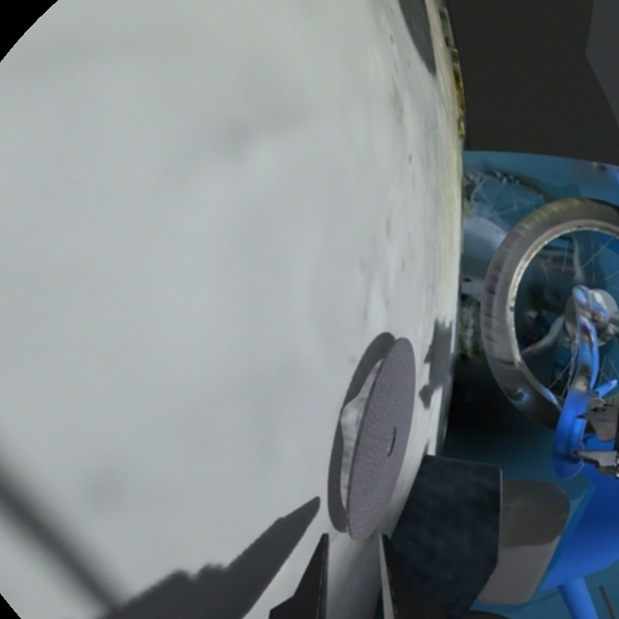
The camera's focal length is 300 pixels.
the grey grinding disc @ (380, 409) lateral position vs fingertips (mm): right 11
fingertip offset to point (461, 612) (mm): right 125, down 273, forward 74
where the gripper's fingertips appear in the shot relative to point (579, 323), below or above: below
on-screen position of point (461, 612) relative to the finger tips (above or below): below
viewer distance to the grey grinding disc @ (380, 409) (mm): 116
